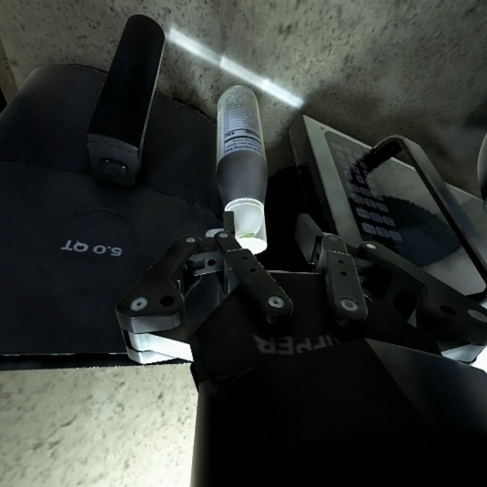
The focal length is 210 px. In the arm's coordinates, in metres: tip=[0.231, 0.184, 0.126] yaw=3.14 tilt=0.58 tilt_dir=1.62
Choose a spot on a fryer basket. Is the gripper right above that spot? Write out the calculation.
Fryer basket: at (127, 121)
Going straight down, the gripper lands at: (259, 186)
Offset right in the image ≈ -0.100 m
Offset up in the image ≈ 0.054 m
Image right, in the arm's axes = (cos(yaw), sin(yaw)) = (cos(3.14), sin(3.14)) = (-1.000, 0.002)
Image up, in the arm's axes = (-sin(yaw), cos(yaw)) = (-0.002, -1.000)
Move = offset right * image right + offset up * image up = -0.100 * (-1.000, 0.002) + 0.054 * (-0.002, -1.000) = (0.100, -0.054) m
Goal = tip + move = (0.231, 0.184) + (0.100, -0.054) = (0.331, 0.130) m
Distance to move = sqrt(0.100^2 + (-0.054)^2) = 0.114 m
Lined up (within 0.02 m)? 0.114 >= 0.02, so no
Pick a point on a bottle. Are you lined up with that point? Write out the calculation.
Bottle: at (233, 141)
Going straight down, the gripper lands at: (259, 186)
Offset right in the image ≈ -0.022 m
Offset up in the image ≈ 0.008 m
Image right, in the arm's axes = (cos(yaw), sin(yaw)) = (cos(3.14), sin(3.14)) = (-1.000, 0.002)
Image up, in the arm's axes = (-sin(yaw), cos(yaw)) = (-0.002, -1.000)
Move = offset right * image right + offset up * image up = -0.022 * (-1.000, 0.002) + 0.008 * (-0.002, -1.000) = (0.022, -0.008) m
Goal = tip + move = (0.231, 0.184) + (0.022, -0.008) = (0.253, 0.176) m
Distance to move = sqrt(0.022^2 + (-0.008)^2) = 0.023 m
Lined up (within 0.02 m)? 0.023 >= 0.02, so no
